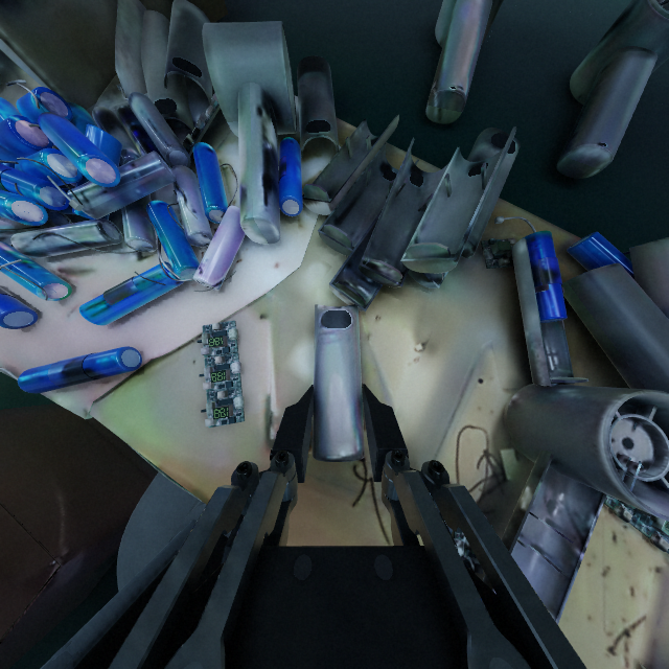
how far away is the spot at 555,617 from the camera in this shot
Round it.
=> Around 10 cm
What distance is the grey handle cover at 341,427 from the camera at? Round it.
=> Around 12 cm
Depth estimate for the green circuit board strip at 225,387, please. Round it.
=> Around 14 cm
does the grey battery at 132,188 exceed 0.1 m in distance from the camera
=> Yes
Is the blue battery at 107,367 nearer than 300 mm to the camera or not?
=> Yes
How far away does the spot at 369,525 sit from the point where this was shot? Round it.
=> Around 13 cm
